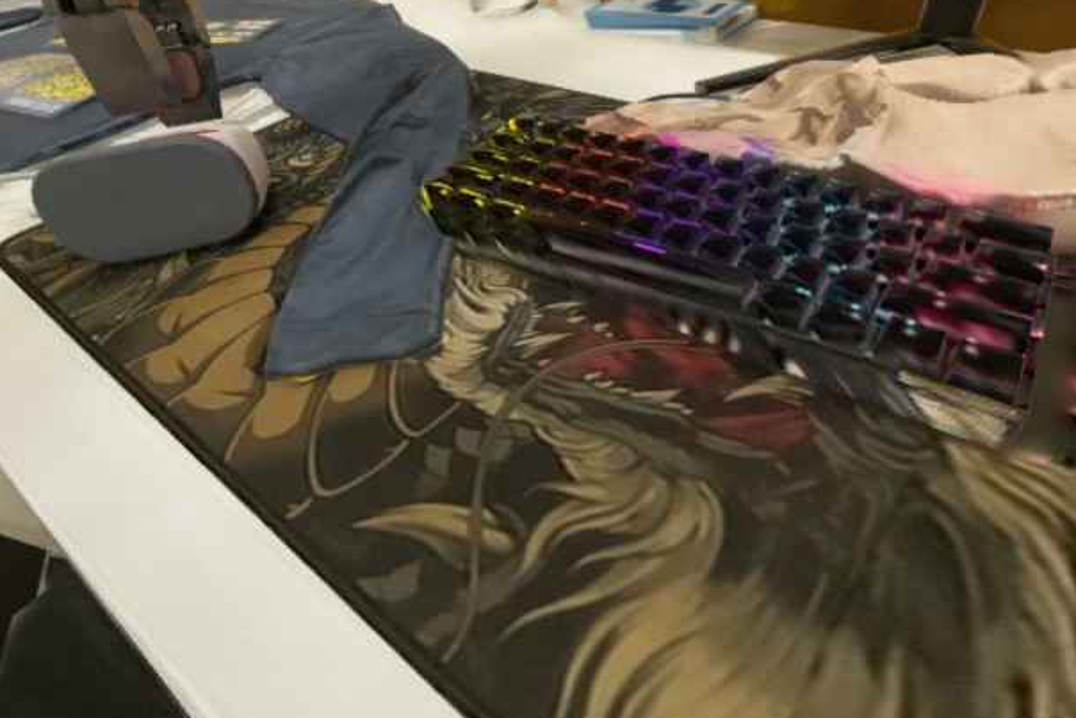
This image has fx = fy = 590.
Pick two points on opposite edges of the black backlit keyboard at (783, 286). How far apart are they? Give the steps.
True span ≈ 28.4 cm
Opposite edges: (411, 206), (1041, 342)
Span in pixels = √((1041 - 411)² + (342 - 206)²) = 645 px
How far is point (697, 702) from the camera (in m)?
0.16
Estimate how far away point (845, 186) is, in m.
0.28
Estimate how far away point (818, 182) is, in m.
0.29
